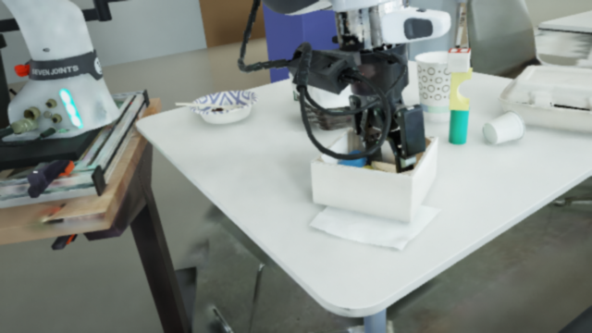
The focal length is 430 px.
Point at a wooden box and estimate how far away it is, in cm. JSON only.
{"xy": [376, 195], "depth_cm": 52.4}
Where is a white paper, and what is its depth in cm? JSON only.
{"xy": [369, 225], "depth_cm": 52.2}
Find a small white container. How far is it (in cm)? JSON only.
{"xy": [506, 126], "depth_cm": 67.2}
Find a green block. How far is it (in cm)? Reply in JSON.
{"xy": [460, 122], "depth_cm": 68.7}
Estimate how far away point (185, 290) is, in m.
1.340
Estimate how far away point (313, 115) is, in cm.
82.0
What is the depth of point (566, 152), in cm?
64.9
